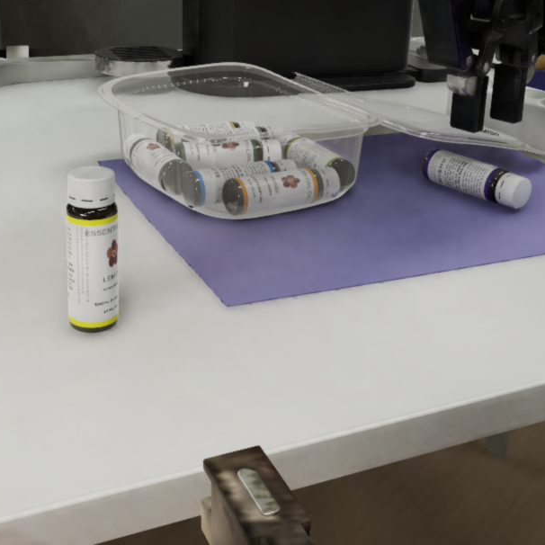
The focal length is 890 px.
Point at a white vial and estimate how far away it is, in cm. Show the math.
Pixel: (470, 174)
Endpoints: (458, 190), (469, 158)
Apparent size = √((469 - 458)² + (190 - 158)²) = 34 px
Actual size ≈ 2.4 cm
Distance = focal length · actual size / apparent size = 890 · 2.4 / 34 = 62.8 cm
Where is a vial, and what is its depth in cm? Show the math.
Pixel: (92, 311)
Endpoints: (91, 166), (93, 332)
Apparent size = √((93 - 91)² + (332 - 166)²) = 166 px
Actual size ≈ 7.9 cm
Distance = focal length · actual size / apparent size = 890 · 7.9 / 166 = 42.4 cm
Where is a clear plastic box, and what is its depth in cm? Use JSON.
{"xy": [285, 173], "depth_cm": 55.8}
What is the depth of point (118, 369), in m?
0.396
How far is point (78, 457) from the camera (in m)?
0.336
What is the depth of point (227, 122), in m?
0.690
